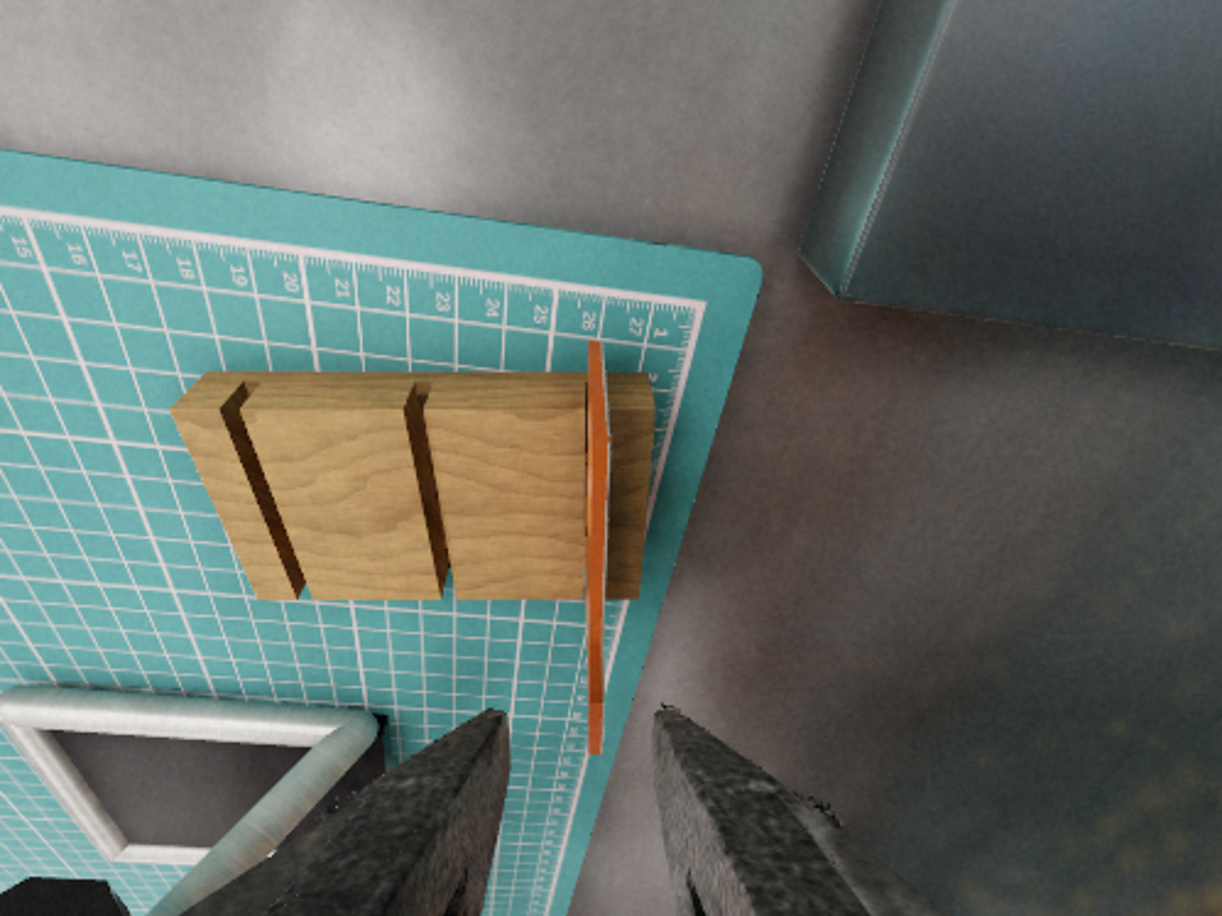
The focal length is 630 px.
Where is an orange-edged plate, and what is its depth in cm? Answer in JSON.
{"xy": [598, 530], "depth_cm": 10.8}
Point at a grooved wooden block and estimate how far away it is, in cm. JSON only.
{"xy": [344, 444], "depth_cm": 12.9}
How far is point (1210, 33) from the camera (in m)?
0.083
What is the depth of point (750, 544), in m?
0.175
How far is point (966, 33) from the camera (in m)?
0.083
